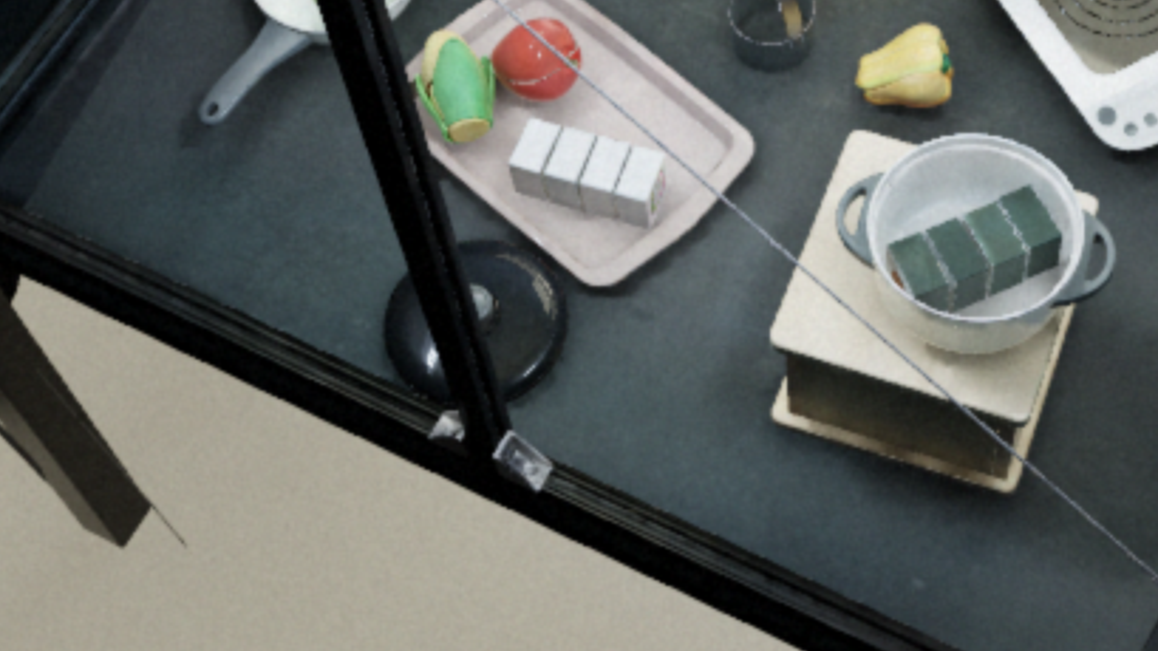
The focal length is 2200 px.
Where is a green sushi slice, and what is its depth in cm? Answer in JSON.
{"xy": [992, 230], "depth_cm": 120.4}
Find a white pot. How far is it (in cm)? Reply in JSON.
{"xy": [932, 174], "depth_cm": 123.7}
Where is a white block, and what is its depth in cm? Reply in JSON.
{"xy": [638, 202], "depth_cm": 136.2}
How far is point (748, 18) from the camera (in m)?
1.473
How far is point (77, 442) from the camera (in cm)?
196.1
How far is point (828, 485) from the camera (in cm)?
129.6
